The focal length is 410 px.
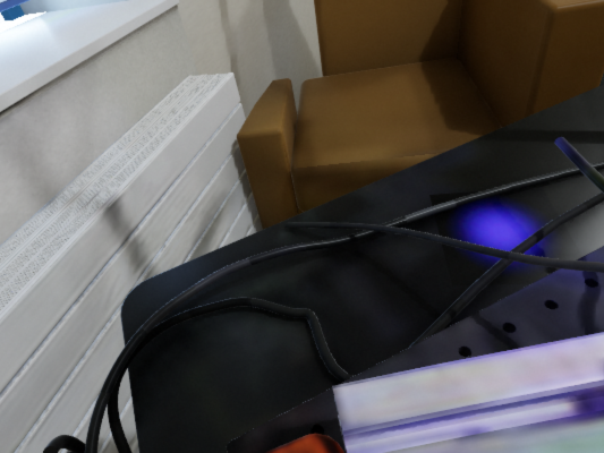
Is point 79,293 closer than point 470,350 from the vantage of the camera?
No

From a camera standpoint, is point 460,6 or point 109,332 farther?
point 460,6

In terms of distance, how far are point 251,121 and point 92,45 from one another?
35.6 centimetres

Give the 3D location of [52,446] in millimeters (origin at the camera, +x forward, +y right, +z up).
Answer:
(172, -108, -96)

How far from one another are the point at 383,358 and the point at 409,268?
0.205ft

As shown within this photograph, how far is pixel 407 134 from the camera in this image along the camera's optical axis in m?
0.938

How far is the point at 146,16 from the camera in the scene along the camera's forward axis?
2.601ft

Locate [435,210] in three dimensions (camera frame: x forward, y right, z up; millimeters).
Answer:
(279, 89, 11)

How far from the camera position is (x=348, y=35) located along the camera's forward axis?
120.1cm

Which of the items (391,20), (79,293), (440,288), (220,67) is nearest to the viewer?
(440,288)

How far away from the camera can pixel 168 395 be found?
21.0 centimetres

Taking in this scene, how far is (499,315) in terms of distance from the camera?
0.204 metres

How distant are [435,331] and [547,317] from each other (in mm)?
50

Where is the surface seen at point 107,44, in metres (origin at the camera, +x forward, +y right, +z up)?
(0.703, -0.343, 0.320)

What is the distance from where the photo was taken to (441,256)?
255 mm

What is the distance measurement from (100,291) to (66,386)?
13.4 cm

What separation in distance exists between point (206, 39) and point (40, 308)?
78.5 centimetres

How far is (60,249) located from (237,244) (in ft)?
1.198

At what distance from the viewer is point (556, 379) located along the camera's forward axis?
137 mm

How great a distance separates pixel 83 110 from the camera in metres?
0.677

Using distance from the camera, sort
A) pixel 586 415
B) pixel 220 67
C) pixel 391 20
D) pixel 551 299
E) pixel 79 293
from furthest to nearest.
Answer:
pixel 391 20
pixel 220 67
pixel 79 293
pixel 551 299
pixel 586 415

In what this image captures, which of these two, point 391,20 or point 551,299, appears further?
point 391,20

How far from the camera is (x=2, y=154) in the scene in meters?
0.552
